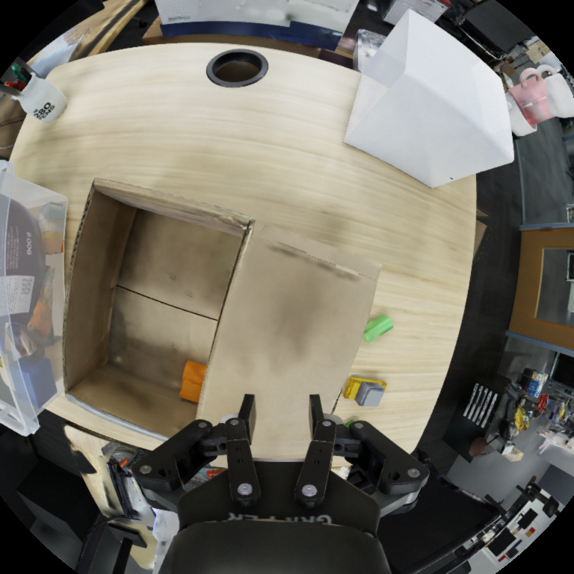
(1) The point at (299, 124) or the white cube located at (457, 99), which one's closer? Format: JSON
Solution: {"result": "white cube located at (457, 99)"}
(2) What depth would a depth sensor at the camera report for the green toy bar located at (384, 326) (mm)? Format: JSON
Solution: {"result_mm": 307}
(3) Work out how far the point at (293, 421) is from the green toy bar located at (384, 326). (in mm) Format: JSON
Solution: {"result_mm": 171}
(4) Compare the depth of the point at (412, 141) and the point at (254, 239). Which is farther? Format: JSON
Solution: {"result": "point at (412, 141)"}
(5) Compare the depth of the point at (83, 450) and the point at (302, 360); which is closer to the camera? Format: JSON
Solution: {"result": "point at (302, 360)"}
